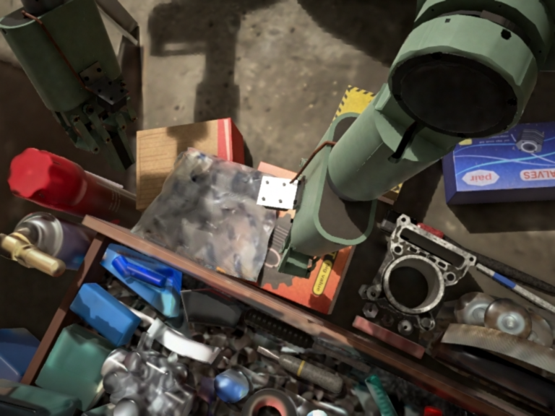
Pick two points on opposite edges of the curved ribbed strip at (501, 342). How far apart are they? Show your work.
Actual size ~ 2.6 cm
Endpoints: (499, 353), (504, 332)
Size in the image = sqrt((504 - 499)**2 + (353 - 332)**2) = 22 px
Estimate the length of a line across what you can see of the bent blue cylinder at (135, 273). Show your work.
Actual size ~ 7.8 cm
Endpoints: (111, 261), (163, 287)
Size in the image = sqrt((163 - 111)**2 + (287 - 261)**2) = 58 px
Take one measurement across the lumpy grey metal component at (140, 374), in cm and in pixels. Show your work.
Actual size ~ 10.4 cm
Endpoints: (101, 374), (188, 374)
Size in the image = 188 - 101 = 87 px
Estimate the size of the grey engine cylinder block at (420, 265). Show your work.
Actual size ~ 11.3 cm
Endpoints: (393, 312), (438, 237)
Size in the image = sqrt((438 - 393)**2 + (312 - 237)**2) = 87 px
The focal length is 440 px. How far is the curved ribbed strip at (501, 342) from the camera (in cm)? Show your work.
Distance = focal length * actual size / size in the image = 440 * 2.6 / 22 = 52.0 cm
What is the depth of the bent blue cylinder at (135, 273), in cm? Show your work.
Distance = focal length * actual size / size in the image = 440 * 7.8 / 58 = 59.2 cm
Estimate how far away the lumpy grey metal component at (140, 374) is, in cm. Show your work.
Distance = focal length * actual size / size in the image = 440 * 10.4 / 87 = 52.6 cm
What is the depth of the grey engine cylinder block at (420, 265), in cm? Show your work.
Distance = focal length * actual size / size in the image = 440 * 11.3 / 87 = 57.1 cm
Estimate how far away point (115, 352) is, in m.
0.538
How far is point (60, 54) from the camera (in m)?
0.432
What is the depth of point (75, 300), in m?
0.572
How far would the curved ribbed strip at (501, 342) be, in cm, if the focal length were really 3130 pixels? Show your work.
Distance = focal length * actual size / size in the image = 3130 * 2.6 / 22 = 369.9 cm
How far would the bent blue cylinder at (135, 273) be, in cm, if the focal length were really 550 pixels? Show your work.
Distance = focal length * actual size / size in the image = 550 * 7.8 / 58 = 74.0 cm
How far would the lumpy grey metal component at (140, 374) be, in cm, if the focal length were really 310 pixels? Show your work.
Distance = focal length * actual size / size in the image = 310 * 10.4 / 87 = 37.1 cm
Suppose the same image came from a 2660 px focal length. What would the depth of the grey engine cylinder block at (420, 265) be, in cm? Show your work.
Distance = focal length * actual size / size in the image = 2660 * 11.3 / 87 = 345.5 cm
